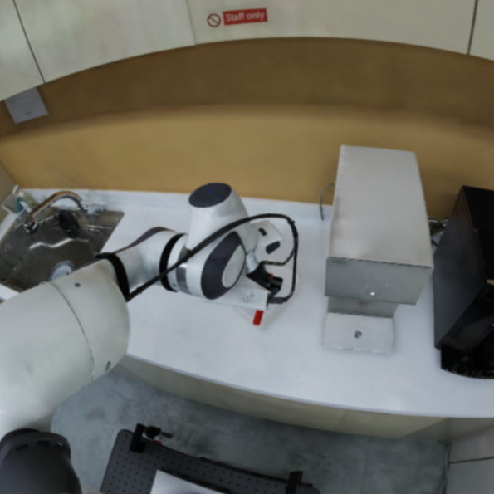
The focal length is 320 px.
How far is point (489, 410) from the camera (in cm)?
63.4
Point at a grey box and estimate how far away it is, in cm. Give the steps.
Position in the image: (335, 329)
Opposite edges: (323, 328), (393, 335)
Apparent span = √((393 − 323)² + (335 − 328)²) = 70 px
Real span ≈ 18.4 cm
Distance = focal length × real span ÷ apparent span = 320 × 18.4 ÷ 70 = 84.1 cm
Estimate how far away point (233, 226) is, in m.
0.440
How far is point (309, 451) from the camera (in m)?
1.322
